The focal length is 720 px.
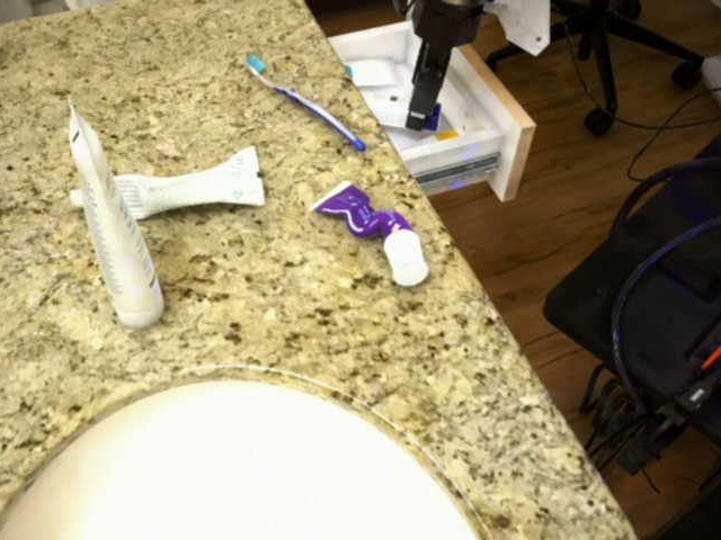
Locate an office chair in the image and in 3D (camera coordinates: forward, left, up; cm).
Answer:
(592, 21), at (204.7, -65.5, 70.3)

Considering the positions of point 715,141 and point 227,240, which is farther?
point 715,141

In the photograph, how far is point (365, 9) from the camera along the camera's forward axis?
7.642ft

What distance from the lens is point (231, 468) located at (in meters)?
0.60

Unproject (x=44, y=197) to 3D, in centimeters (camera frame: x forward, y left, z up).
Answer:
(64.3, 28.7, 6.6)

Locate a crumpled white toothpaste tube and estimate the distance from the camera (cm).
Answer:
[204, 186], 61.2 cm

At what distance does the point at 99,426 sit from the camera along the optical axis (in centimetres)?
55.1

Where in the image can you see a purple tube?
(343, 195)

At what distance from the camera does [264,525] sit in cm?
58.6

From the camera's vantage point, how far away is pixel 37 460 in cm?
49.2

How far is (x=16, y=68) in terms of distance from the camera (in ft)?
2.49

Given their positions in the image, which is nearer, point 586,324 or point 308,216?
point 308,216

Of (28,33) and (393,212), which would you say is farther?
(28,33)

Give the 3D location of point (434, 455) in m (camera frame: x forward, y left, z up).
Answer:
(0.503, -0.052, -0.130)

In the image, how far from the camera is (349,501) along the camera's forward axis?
0.57 m

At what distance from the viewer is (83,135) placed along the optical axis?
0.42 m

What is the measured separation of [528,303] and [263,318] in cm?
115.1

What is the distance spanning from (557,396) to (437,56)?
926mm

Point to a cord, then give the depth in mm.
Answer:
[638,399], 688 mm

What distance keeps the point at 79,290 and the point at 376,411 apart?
26.3cm

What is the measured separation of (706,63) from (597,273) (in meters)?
1.72
